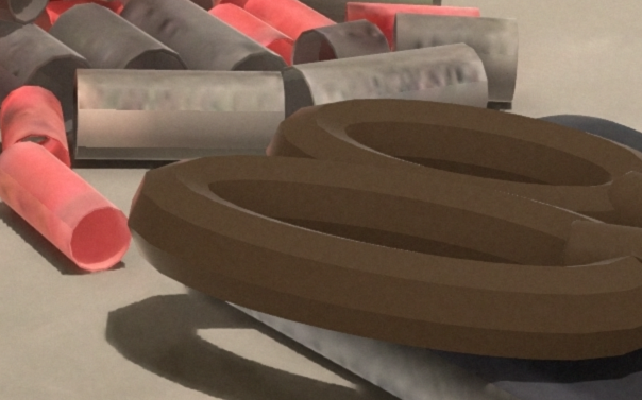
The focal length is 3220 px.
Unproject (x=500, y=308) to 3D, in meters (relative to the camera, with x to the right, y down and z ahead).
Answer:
(0.018, 0.011, 0.328)

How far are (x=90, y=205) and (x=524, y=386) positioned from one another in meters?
0.066

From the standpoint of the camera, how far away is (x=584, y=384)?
1.087 ft

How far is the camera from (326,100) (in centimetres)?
40.9

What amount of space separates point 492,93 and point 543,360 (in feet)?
0.336

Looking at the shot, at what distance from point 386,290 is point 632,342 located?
0.026m

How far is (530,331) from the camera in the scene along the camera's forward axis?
32.8 cm

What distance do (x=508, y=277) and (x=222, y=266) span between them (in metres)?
0.031

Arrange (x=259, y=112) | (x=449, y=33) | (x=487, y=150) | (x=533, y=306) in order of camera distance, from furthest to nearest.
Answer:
(x=449, y=33) > (x=259, y=112) > (x=487, y=150) > (x=533, y=306)

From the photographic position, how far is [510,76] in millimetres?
432

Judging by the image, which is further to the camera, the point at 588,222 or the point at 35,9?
the point at 35,9

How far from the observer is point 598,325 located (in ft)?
1.079

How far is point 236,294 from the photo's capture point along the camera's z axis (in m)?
0.338

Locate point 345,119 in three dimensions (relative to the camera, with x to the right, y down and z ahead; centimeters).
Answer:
(0.3, -0.9, 37.2)

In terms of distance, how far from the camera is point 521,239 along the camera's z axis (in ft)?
1.133

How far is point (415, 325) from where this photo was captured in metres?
0.330

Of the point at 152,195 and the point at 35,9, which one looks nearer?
the point at 152,195
